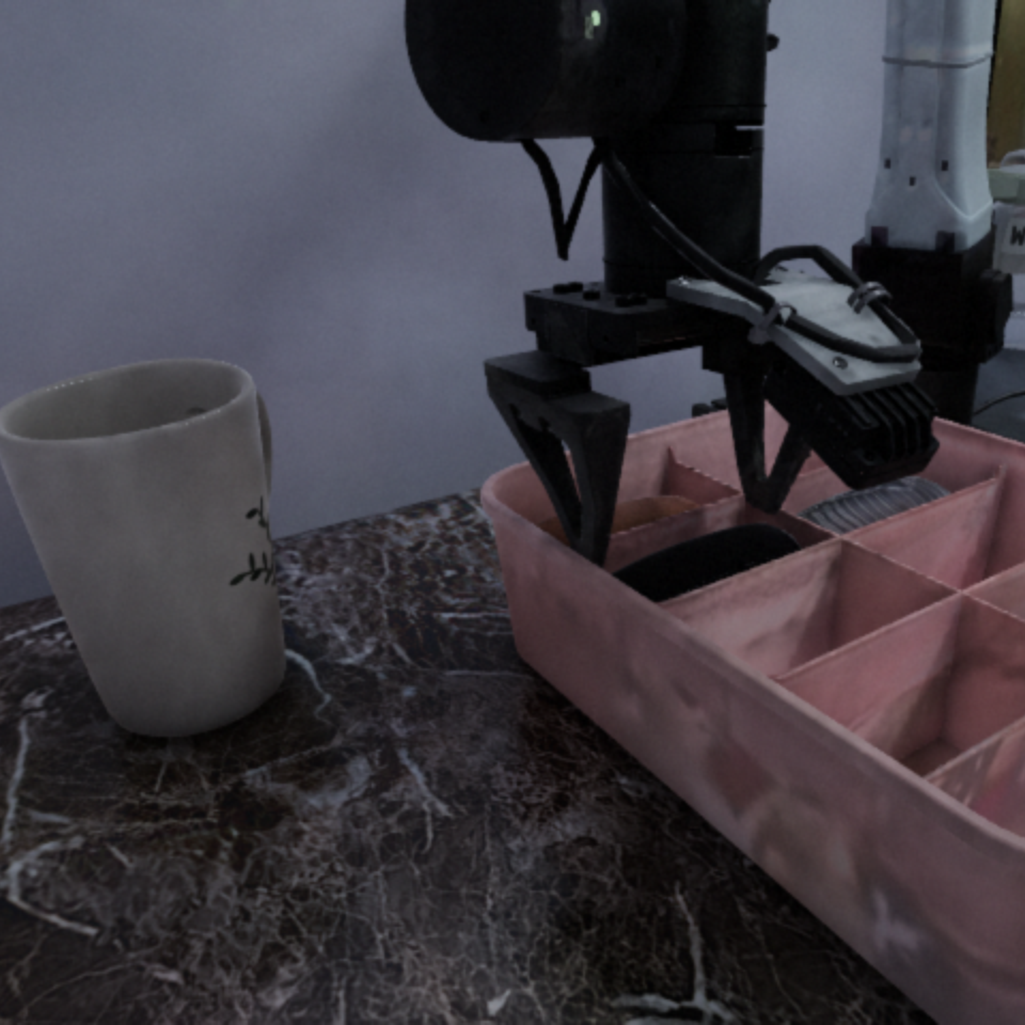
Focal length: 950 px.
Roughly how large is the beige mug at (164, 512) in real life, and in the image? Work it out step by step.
Real span ≈ 15.7 cm
Edges: (107, 369), (245, 715)
Span in the image = √((245 − 107)² + (715 − 369)²) = 373 px
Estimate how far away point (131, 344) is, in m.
0.56
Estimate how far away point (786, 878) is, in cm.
30.9
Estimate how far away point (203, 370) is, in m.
0.41
